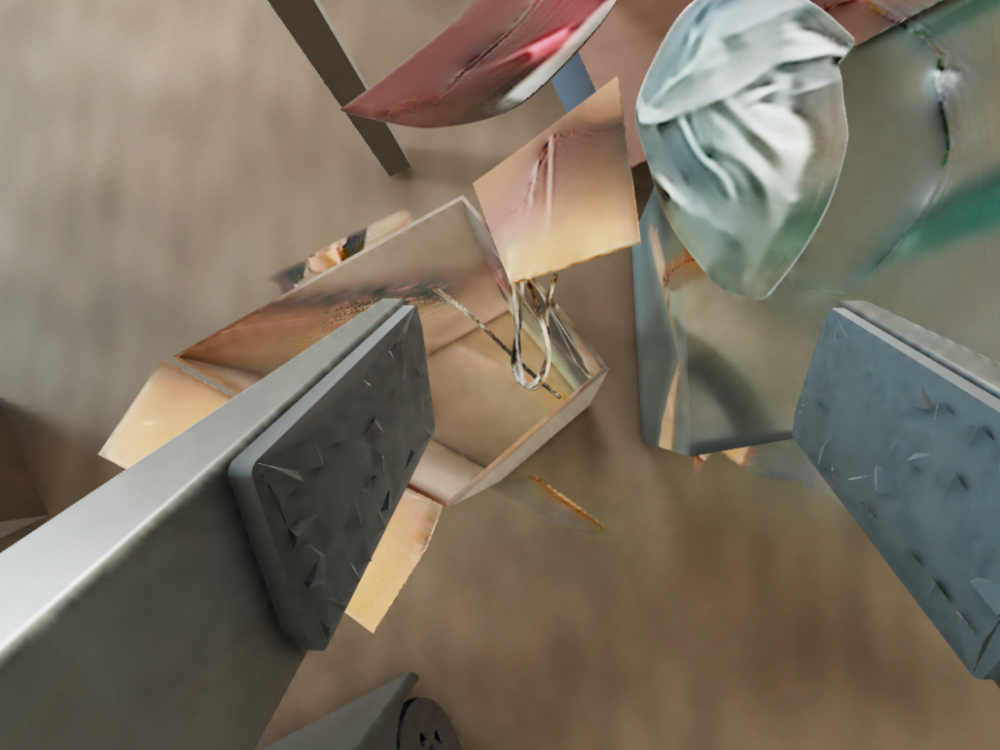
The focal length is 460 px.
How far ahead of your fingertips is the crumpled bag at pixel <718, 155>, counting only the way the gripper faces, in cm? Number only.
29.2
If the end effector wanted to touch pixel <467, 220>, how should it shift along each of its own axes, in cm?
left by 11.8, down by 3.1, forward by 42.9
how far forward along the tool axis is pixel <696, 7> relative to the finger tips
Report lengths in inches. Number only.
14.0
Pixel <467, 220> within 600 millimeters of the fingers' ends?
Yes
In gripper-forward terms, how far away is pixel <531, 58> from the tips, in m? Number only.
0.288
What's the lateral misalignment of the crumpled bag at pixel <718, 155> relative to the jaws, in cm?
right by 9.2
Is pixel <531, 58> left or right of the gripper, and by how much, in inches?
left by 1.4
